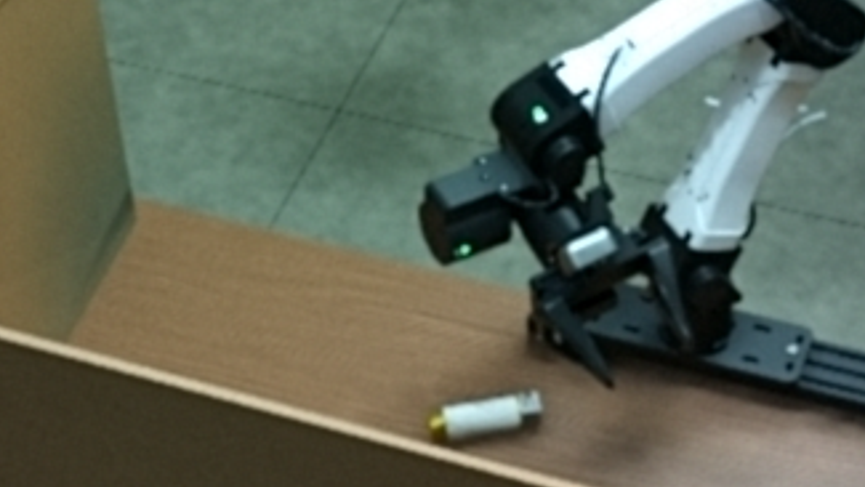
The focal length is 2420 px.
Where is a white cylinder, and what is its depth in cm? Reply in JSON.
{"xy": [485, 413], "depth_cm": 218.8}
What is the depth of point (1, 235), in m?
2.175
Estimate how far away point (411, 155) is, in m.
3.558
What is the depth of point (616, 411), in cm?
220.9
